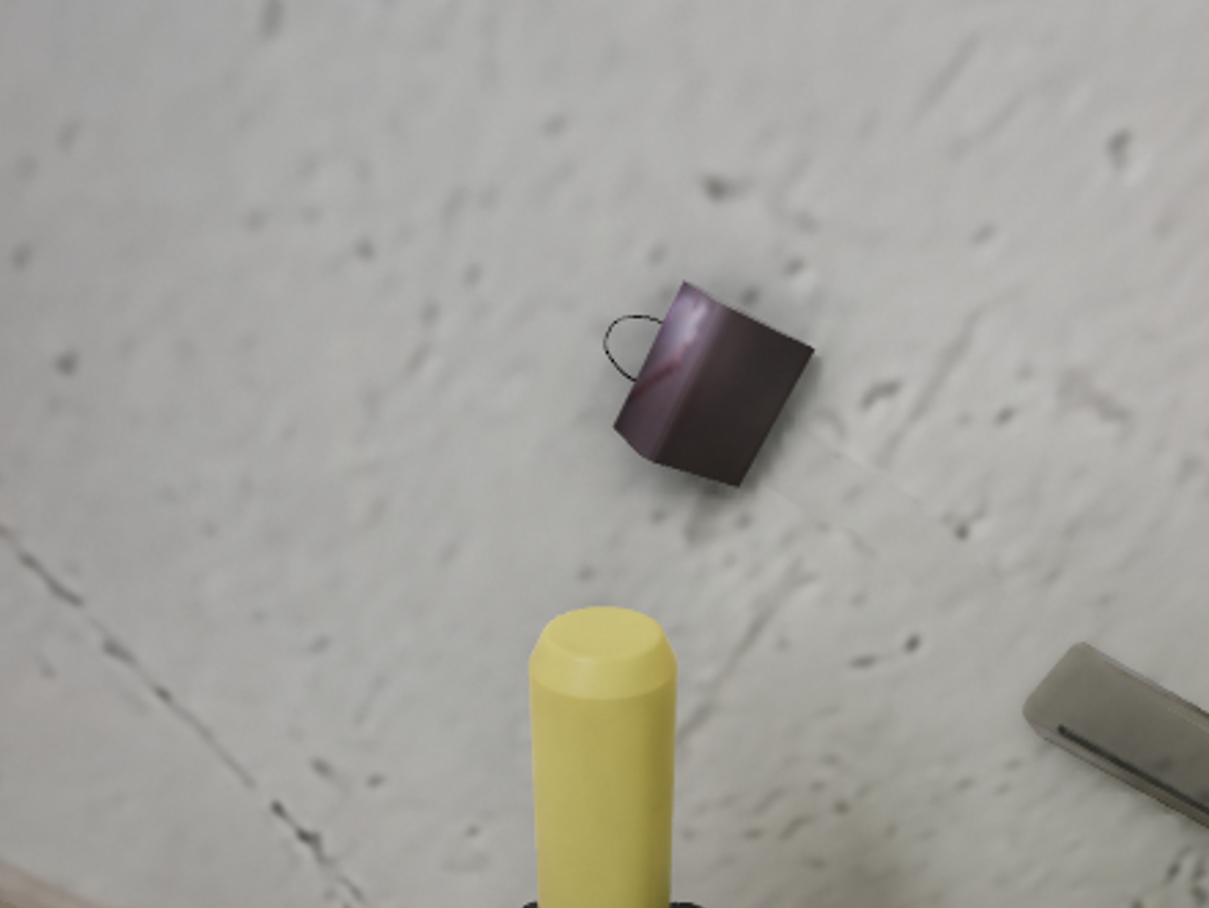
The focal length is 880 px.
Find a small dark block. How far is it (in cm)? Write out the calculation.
Position in the image: (711, 368)
Opposite edges: (648, 460), (730, 304)
Span in pixels = √((730 - 648)² + (460 - 304)²) = 176 px
Real span ≈ 1.9 cm
Depth = focal length × real span / span in pixels = 880 × 1.9 / 176 = 9.5 cm
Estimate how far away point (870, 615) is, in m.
0.122
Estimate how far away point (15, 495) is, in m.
0.117
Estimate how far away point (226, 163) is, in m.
0.101
